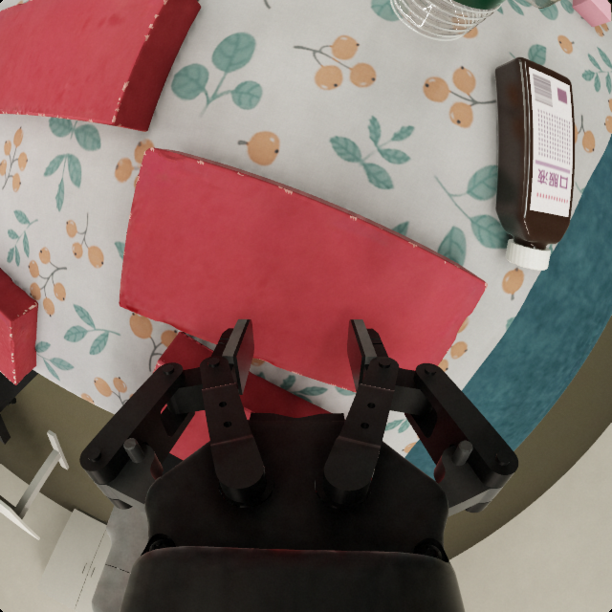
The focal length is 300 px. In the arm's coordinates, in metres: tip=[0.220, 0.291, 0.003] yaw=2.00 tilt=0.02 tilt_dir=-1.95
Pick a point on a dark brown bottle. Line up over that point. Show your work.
Dark brown bottle: pixel (526, 165)
Spot straight below the gripper: (302, 312)
Error right in the image ≈ 0.154 m
Error up in the image ≈ 0.106 m
Image right, in the arm's axes = (cos(yaw), sin(yaw)) = (cos(2.00), sin(2.00)) = (-0.416, 0.909)
Image up, in the arm's axes = (-sin(yaw), cos(yaw)) = (-0.909, -0.416)
Move = error right × image right + error up × image up = 0.154 × (-0.416, 0.909) + 0.106 × (-0.909, -0.416) = (-0.160, 0.096) m
Goal = tip + move = (0.220, 0.291) + (-0.160, 0.096) = (0.060, 0.387) m
Length of the move = √((-0.160)² + 0.096²) = 0.187 m
Already lined up (within 0.02 m)? 0.187 ≥ 0.02, so no
